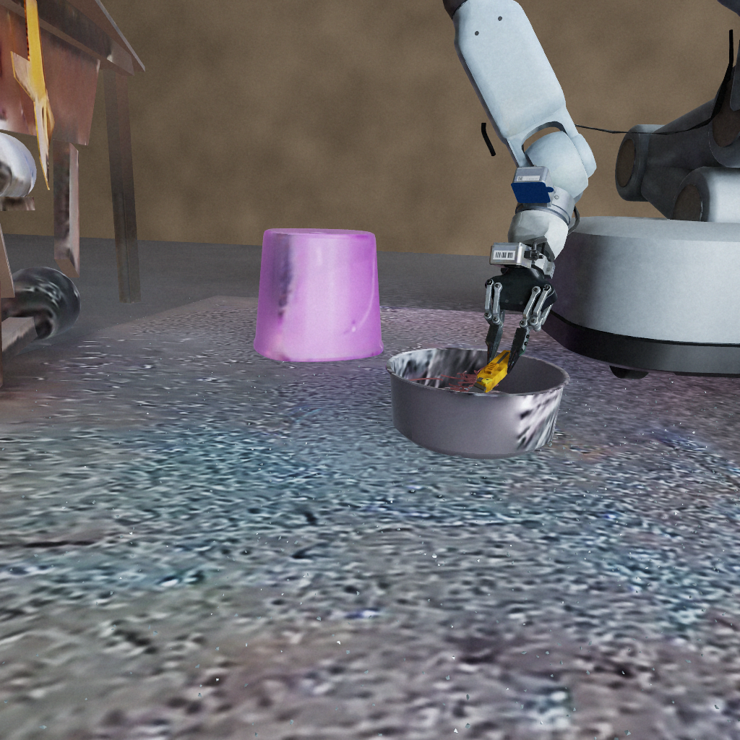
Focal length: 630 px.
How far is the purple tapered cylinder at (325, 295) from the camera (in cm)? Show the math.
True span ≈ 22.8 cm
Edges: (258, 295), (378, 295)
Apparent span = 378 - 258 = 120 px
Distance = focal length * true span / apparent span = 630 * 22.8 / 120 = 119.7 cm
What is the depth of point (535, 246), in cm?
76.8
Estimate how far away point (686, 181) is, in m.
1.068
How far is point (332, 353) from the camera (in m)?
1.167
